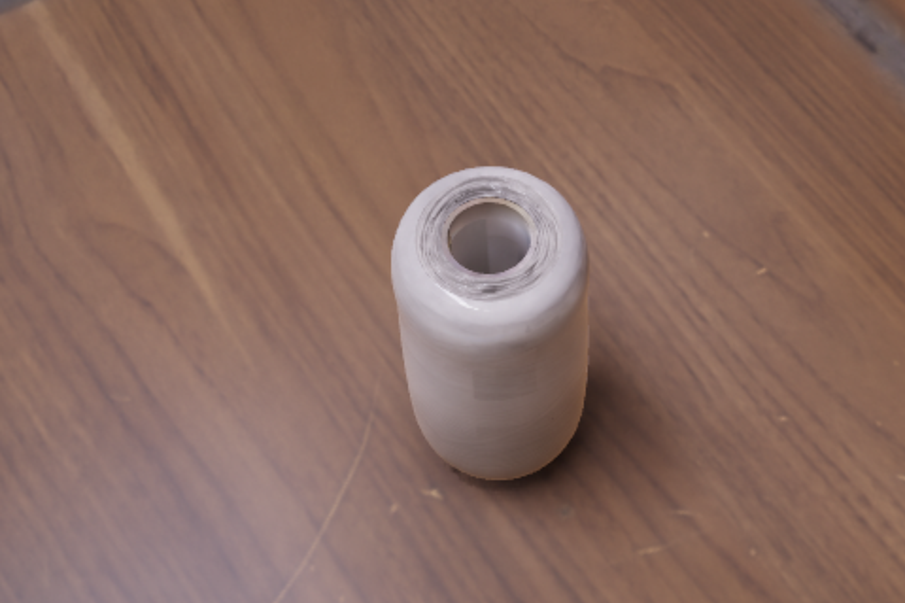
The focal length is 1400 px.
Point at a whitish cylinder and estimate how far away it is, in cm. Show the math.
Pixel: (463, 318)
Opposite edges: (399, 324), (589, 324)
Apparent size = 589 - 399 = 190 px
Real size ≈ 4.8 cm
Distance = focal length · real size / apparent size = 1400 · 4.8 / 190 = 35.4 cm
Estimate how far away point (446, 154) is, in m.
0.473
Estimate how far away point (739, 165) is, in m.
0.476
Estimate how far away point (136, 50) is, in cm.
48.8
